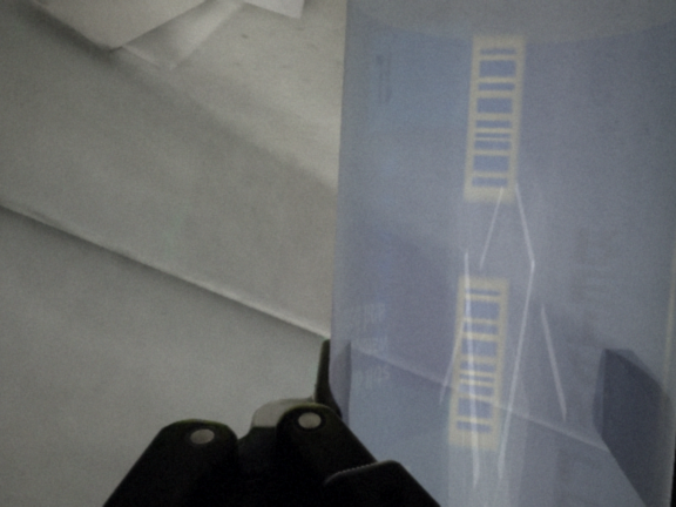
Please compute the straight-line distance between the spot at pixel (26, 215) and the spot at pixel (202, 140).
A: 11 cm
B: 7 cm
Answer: A
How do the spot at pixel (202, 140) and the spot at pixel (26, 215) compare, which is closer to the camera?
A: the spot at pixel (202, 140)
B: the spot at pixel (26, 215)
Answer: B
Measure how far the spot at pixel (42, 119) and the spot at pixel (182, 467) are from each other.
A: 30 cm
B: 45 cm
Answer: A
